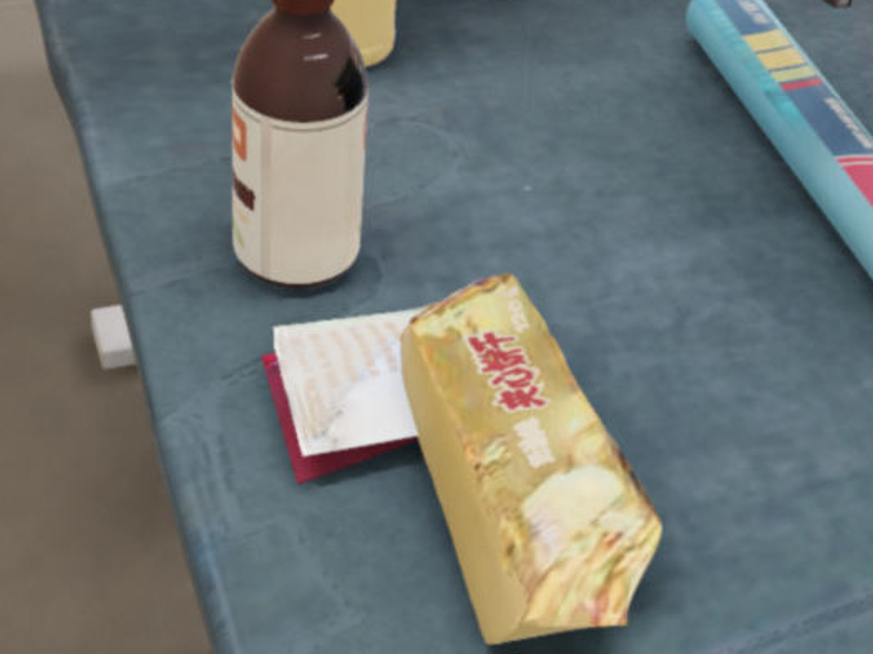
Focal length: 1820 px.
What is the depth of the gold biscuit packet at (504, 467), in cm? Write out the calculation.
True size ≈ 8.6 cm
Opposite edges: (436, 490), (608, 433)
Apparent size = √((608 − 436)² + (490 − 433)²) = 181 px
Depth = focal length × true size / apparent size = 1820 × 8.6 / 181 = 86.5 cm
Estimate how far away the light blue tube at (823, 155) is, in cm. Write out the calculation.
True size ≈ 4.8 cm
Opposite edges: (796, 177), (862, 127)
Apparent size = √((862 − 796)² + (177 − 127)²) = 83 px
Depth = focal length × true size / apparent size = 1820 × 4.8 / 83 = 105.3 cm
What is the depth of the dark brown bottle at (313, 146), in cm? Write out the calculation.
True size ≈ 6.8 cm
Opposite edges: (232, 146), (364, 146)
Apparent size = 364 − 232 = 132 px
Depth = focal length × true size / apparent size = 1820 × 6.8 / 132 = 93.8 cm
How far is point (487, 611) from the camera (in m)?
0.82
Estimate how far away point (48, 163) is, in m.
2.21
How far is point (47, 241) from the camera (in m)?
2.10
